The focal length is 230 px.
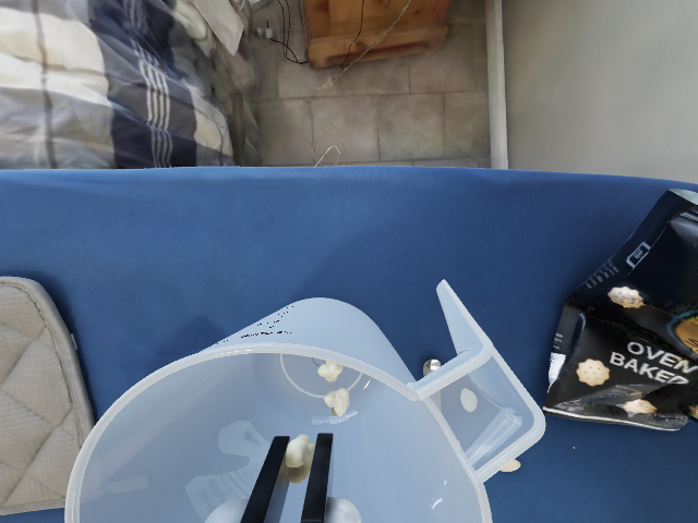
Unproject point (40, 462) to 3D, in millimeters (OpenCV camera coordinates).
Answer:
(-256, 167, 192)

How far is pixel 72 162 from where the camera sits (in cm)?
39.5

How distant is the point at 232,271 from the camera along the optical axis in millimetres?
189

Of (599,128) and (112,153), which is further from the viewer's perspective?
(599,128)

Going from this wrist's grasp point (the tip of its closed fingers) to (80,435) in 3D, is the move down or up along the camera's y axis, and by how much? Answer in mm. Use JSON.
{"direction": "down", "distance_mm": 55}

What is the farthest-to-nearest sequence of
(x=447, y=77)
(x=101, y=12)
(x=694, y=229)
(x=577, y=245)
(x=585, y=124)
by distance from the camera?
(x=447, y=77)
(x=585, y=124)
(x=101, y=12)
(x=577, y=245)
(x=694, y=229)

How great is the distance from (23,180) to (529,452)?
1.556 ft

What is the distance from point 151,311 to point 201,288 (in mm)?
47

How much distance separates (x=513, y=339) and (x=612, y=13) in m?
0.969

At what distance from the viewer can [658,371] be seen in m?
0.156

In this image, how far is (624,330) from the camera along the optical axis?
16.7 centimetres

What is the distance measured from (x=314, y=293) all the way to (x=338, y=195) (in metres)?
0.082

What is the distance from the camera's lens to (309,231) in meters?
0.186

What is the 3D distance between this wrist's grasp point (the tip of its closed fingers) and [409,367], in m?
0.110

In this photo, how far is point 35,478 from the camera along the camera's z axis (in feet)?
0.640

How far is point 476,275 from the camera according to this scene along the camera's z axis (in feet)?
0.611

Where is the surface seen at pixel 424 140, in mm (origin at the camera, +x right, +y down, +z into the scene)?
(357, -572, 1088)

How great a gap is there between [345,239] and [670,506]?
35.8 centimetres

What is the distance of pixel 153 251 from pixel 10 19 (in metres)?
0.594

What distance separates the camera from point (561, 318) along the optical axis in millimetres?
183

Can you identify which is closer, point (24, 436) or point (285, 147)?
point (24, 436)

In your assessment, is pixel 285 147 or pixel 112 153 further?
pixel 285 147

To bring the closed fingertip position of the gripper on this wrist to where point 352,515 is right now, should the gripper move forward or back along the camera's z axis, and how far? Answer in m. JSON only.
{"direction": "back", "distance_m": 0.032}

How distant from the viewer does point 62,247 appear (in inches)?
7.49

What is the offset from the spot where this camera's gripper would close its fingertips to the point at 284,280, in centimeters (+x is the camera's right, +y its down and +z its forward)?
(-3.2, -7.4, 8.2)

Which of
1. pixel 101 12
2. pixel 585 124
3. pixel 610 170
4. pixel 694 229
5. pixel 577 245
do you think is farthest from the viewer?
pixel 585 124

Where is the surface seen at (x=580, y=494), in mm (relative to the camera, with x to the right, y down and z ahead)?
(198, 199, 197)
